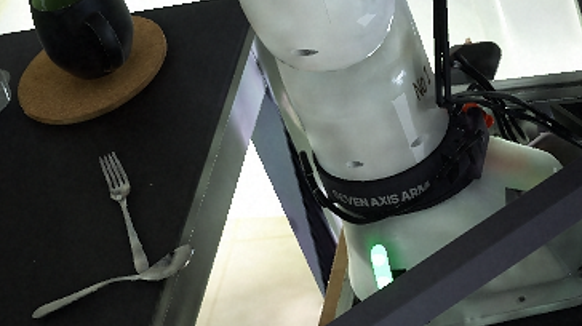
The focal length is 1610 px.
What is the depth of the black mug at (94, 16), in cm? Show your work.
Real size: about 10.3 cm
Endpoints: (41, 43), (124, 1)
Size in the image = sqrt((124 - 41)^2 + (43 - 1)^2) = 93 px
Distance from the camera = focal length * real size / size in the image = 1610 * 10.3 / 93 = 178.3 cm
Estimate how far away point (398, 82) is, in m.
1.199
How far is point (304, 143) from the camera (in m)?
1.966
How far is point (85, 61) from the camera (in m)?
1.782
